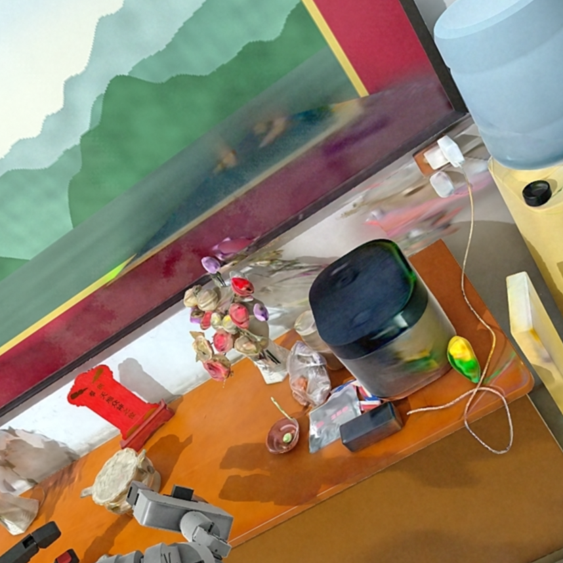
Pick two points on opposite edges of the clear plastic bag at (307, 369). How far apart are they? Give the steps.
Actual span ≈ 17.3 cm
Edges: (302, 341), (314, 407)
Apparent span = √((314 − 302)² + (407 − 341)²) = 67 px
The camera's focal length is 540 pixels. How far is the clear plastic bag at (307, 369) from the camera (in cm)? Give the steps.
Depth = focal length × actual span / apparent span = 540 × 17.3 / 67 = 139.4 cm
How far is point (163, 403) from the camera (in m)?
1.71
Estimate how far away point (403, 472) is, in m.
1.26
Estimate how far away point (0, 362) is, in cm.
155.6
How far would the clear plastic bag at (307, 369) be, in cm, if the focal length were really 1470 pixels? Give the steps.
Depth = focal length × actual span / apparent span = 1470 × 17.3 / 67 = 379.6 cm
